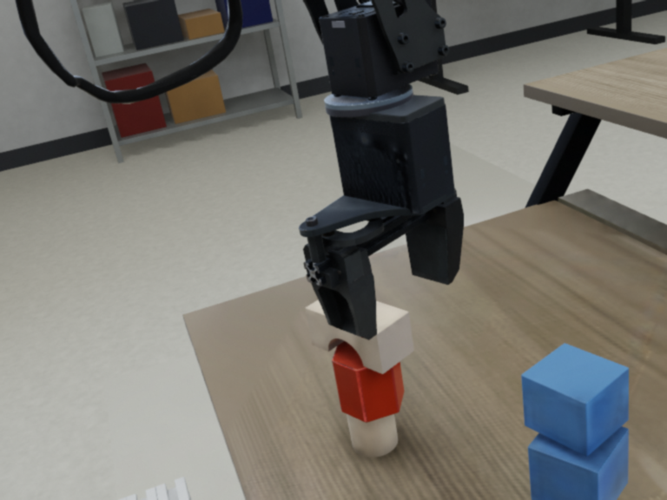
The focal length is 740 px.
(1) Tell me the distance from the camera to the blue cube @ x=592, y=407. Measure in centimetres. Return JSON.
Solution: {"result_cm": 28.5}
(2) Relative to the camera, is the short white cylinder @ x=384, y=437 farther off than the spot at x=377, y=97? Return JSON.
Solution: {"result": true}
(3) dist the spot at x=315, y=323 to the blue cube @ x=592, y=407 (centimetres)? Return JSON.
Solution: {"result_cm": 21.8}
